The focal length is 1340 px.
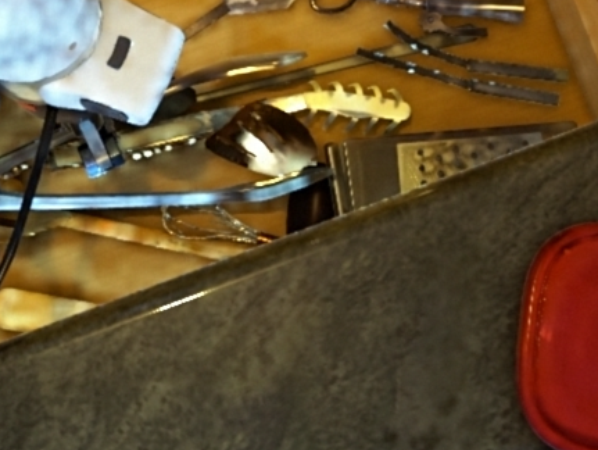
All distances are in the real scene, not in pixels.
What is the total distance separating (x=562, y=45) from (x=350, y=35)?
0.566 feet

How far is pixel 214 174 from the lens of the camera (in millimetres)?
1078

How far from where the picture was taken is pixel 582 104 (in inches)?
43.12

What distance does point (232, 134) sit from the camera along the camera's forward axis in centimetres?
105.4

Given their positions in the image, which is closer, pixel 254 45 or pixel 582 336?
pixel 582 336

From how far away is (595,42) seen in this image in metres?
1.030

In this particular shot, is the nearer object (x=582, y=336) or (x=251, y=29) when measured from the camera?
(x=582, y=336)

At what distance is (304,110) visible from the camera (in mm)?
1084

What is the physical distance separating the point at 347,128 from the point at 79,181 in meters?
0.219

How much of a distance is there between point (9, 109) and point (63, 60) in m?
0.318

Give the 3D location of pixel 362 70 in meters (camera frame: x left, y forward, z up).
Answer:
(-0.052, 1.087, 0.126)

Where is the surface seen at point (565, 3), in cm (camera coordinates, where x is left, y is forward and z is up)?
(-20.9, 105.3, 17.4)

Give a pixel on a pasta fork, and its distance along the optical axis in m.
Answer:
(401, 110), 1.057 m

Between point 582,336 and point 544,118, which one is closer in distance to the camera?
point 582,336

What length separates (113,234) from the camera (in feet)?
3.471

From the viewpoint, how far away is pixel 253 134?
108.1 cm

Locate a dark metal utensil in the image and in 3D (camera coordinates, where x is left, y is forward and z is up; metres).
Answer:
(491, 89), at (-0.155, 1.086, 0.109)

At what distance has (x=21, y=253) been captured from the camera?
106.8 cm

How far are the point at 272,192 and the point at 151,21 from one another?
235mm
